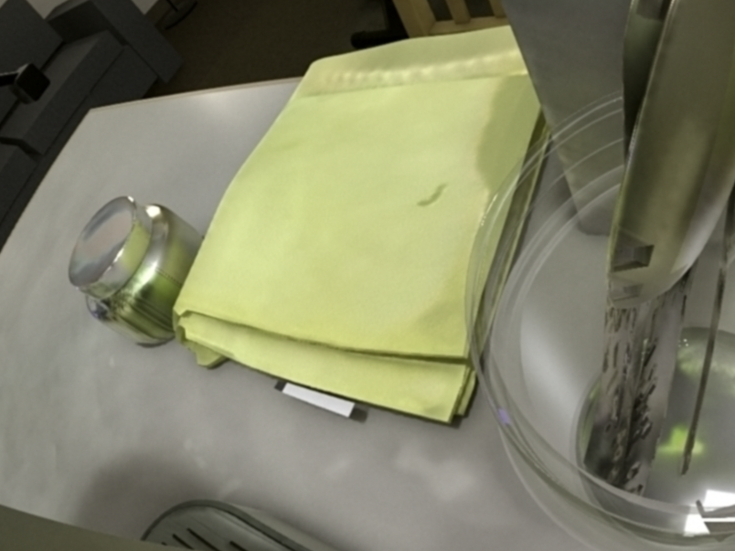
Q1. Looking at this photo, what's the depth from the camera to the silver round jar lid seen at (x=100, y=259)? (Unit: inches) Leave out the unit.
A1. 11.2

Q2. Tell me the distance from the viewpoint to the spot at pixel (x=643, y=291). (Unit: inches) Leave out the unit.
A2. 2.7

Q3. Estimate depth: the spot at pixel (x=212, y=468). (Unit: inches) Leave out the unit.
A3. 10.2

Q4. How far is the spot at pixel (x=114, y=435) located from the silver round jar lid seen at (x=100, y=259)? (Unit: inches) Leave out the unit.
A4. 4.2

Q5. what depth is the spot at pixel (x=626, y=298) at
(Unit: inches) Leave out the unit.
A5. 2.8

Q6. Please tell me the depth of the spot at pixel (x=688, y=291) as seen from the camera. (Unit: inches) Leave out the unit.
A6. 3.6

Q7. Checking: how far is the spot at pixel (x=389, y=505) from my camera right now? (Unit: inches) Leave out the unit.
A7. 8.2

